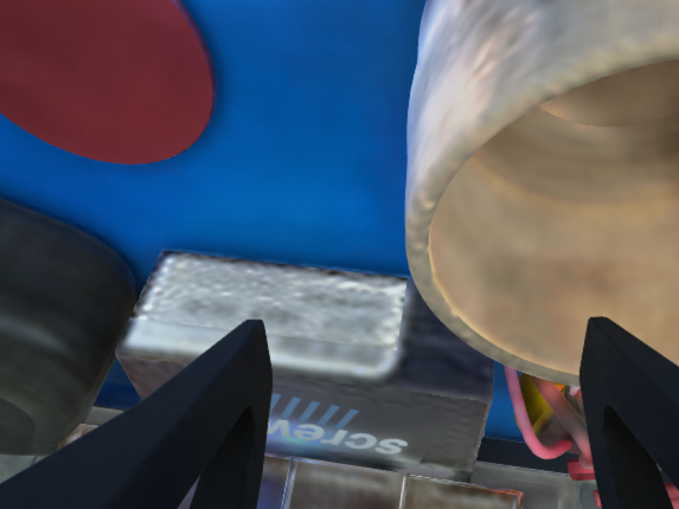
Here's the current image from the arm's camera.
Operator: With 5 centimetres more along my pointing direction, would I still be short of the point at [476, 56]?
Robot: No
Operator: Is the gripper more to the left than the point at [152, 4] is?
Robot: No
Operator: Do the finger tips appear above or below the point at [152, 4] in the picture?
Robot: Below
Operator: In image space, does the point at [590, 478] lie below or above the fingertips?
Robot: Below
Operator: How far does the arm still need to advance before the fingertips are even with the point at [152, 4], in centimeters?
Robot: 10.7 centimetres
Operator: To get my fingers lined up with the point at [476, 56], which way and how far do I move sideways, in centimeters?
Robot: Right: 0.8 centimetres
